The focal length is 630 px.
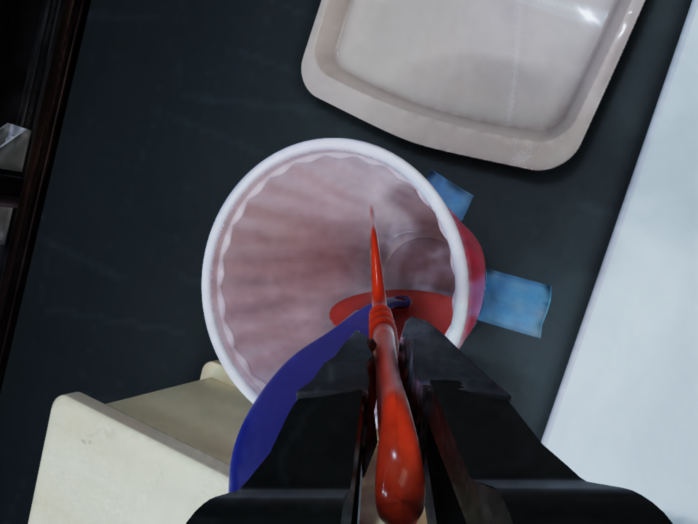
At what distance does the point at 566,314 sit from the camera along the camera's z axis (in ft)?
0.926

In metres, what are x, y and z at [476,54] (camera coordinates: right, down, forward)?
(0.061, -0.099, 0.299)

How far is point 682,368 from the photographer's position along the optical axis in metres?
0.256

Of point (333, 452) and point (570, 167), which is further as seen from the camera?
point (570, 167)

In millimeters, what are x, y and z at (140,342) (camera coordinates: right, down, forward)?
(-128, 49, 387)

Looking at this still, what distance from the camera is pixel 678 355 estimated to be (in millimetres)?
257

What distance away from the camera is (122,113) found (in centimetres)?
39.6

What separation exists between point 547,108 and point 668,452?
15.5 cm

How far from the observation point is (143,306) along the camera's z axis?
0.387 meters

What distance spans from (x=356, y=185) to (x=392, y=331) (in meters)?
0.114

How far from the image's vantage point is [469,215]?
30.1 centimetres

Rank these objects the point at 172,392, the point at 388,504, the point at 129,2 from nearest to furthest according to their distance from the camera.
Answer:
the point at 388,504, the point at 172,392, the point at 129,2

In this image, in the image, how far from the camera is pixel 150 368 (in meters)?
0.384

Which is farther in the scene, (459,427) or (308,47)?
(308,47)

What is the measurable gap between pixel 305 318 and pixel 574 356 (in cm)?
11.9

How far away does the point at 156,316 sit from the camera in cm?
38.2

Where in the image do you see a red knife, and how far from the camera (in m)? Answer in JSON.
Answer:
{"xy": [399, 431], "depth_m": 0.101}

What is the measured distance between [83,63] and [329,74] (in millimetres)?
189
